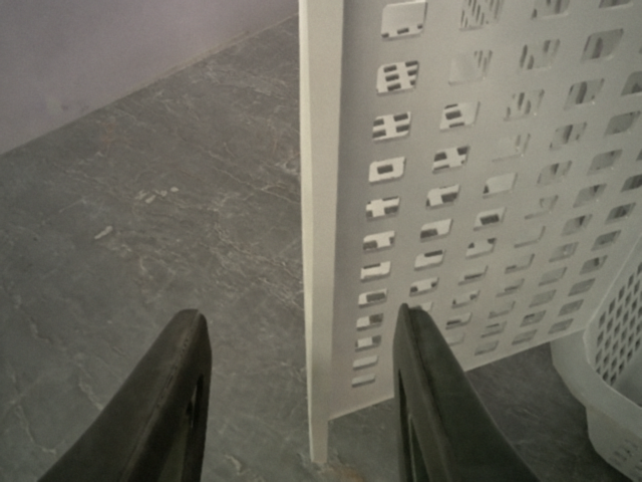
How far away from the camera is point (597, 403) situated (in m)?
0.236

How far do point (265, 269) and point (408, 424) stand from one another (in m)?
0.339

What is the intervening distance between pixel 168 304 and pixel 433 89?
1.137 ft

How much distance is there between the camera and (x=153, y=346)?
9.3 cm

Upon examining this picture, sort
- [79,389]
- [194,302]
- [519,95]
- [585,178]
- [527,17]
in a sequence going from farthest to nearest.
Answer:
[194,302] > [79,389] > [519,95] > [585,178] > [527,17]

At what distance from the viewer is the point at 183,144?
543 mm

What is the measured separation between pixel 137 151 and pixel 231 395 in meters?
0.276

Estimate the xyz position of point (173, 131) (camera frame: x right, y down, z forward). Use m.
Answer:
(-0.142, -0.106, 0.558)

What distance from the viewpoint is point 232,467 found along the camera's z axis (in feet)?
1.102

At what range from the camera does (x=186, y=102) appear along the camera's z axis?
588 millimetres

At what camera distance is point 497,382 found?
1.182 ft

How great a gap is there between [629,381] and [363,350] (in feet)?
0.838

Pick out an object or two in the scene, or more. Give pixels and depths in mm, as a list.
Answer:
- white plastic basket [476,53]: 323 mm

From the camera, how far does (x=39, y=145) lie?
1.827 feet

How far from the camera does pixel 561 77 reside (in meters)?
0.113

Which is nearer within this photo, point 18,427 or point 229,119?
point 18,427

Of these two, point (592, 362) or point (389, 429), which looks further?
point (389, 429)

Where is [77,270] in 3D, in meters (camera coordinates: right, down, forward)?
(-0.187, 0.023, 0.446)
